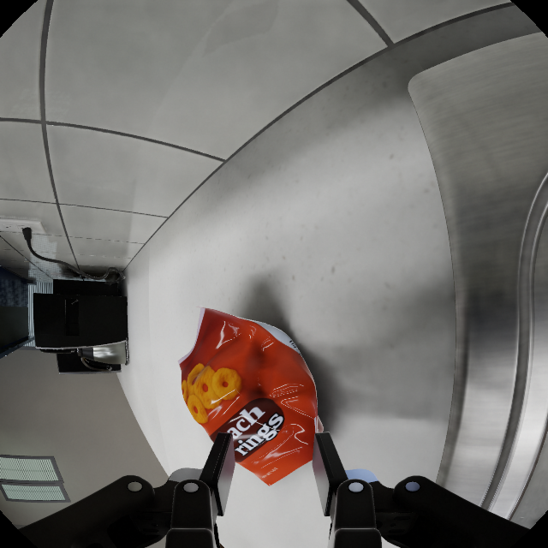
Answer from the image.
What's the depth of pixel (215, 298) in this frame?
Looks like 25.5 cm.

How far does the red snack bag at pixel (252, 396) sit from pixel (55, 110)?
27.6 cm

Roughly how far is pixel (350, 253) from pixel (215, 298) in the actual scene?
Approximately 16.3 cm.

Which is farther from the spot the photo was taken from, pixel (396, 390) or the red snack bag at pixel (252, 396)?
The red snack bag at pixel (252, 396), by depth.

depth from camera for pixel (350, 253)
13.7 cm or so.

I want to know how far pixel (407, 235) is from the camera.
Estimated at 11.1 cm.

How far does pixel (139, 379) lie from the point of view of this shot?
Somewhere near 64.0 cm.

